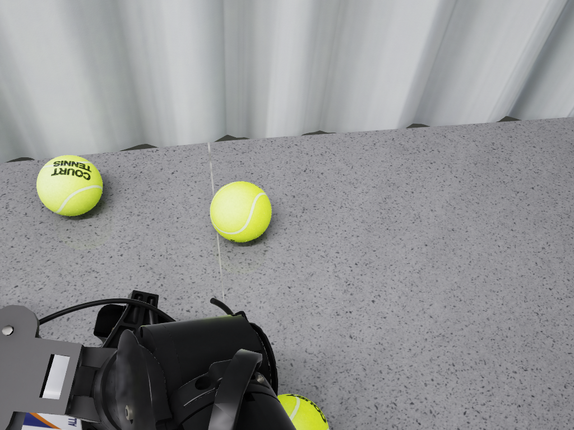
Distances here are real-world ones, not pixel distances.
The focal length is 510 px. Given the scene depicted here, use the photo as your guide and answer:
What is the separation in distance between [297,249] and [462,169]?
0.260m

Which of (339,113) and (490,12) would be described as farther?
(339,113)

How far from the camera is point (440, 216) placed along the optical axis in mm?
620

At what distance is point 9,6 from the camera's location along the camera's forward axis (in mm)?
478

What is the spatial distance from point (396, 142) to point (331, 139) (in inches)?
3.52

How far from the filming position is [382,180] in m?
0.649

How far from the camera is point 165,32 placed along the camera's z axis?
1.756 feet

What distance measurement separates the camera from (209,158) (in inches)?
25.58

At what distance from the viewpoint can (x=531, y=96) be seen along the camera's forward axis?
0.735 meters

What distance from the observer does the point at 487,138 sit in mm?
713

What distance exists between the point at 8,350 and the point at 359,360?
1.039ft

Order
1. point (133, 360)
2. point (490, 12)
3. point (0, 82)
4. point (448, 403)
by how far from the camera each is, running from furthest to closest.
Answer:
point (490, 12) → point (0, 82) → point (448, 403) → point (133, 360)

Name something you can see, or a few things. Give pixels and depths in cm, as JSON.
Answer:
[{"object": "yellow tennis ball", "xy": [63, 185], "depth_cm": 53.0}]

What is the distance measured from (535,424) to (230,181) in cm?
41.3

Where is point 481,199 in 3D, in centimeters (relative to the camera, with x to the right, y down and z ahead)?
(24.6, -2.0, 64.2)

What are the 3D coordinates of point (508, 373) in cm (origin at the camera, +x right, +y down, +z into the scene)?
(21.8, 15.6, 50.3)

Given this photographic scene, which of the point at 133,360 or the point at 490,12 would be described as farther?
the point at 490,12

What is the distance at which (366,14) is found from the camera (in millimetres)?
575
